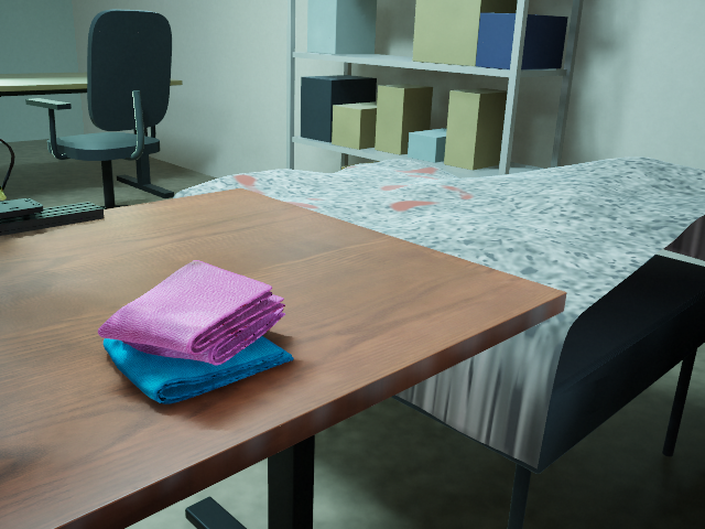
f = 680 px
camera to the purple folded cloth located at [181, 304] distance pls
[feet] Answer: About 2.3 feet.
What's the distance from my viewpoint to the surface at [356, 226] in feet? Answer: About 4.1 feet.
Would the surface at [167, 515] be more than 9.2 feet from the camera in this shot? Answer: Nope.
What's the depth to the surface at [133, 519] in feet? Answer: About 1.8 feet.
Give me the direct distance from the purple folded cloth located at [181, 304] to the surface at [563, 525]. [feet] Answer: About 4.2 feet.
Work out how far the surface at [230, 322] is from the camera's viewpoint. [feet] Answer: About 2.3 feet.
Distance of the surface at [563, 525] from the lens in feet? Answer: About 5.3 feet.
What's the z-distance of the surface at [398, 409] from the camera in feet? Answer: About 6.8 feet.
